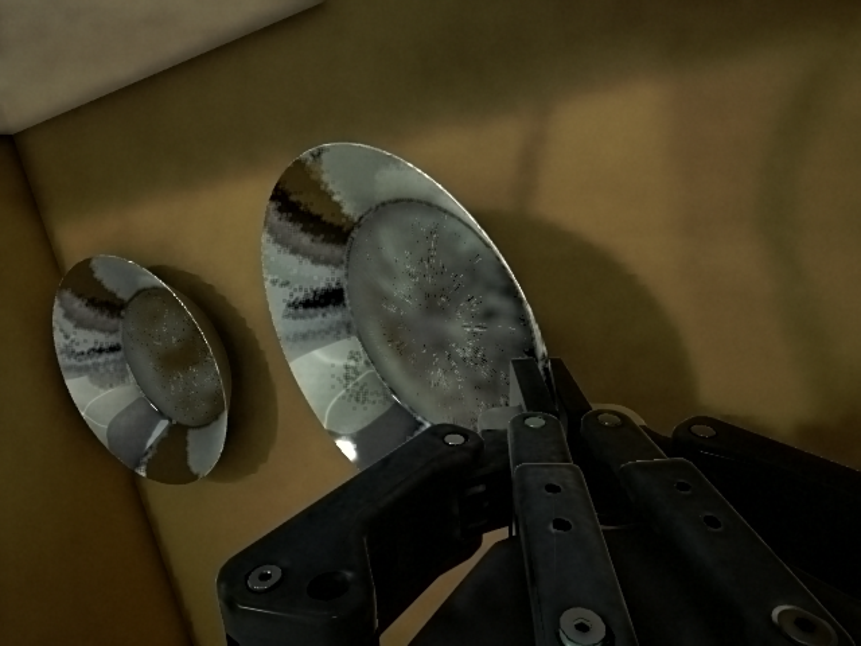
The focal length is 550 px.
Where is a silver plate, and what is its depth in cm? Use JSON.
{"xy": [143, 407], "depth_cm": 34.2}
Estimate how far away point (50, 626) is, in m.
0.329
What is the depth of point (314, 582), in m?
0.081
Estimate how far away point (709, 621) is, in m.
0.074
